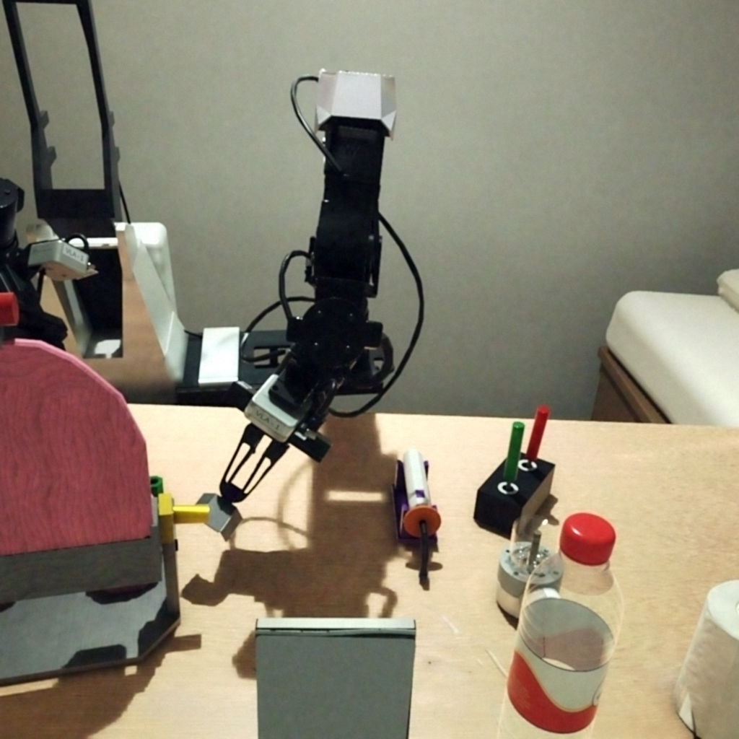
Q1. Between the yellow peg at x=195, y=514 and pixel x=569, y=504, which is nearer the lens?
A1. the yellow peg at x=195, y=514

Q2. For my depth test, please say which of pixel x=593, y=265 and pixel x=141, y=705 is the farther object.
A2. pixel x=593, y=265

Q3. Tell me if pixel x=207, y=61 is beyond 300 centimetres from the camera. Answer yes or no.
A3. no

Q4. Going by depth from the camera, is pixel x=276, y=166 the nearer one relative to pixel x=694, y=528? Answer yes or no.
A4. no

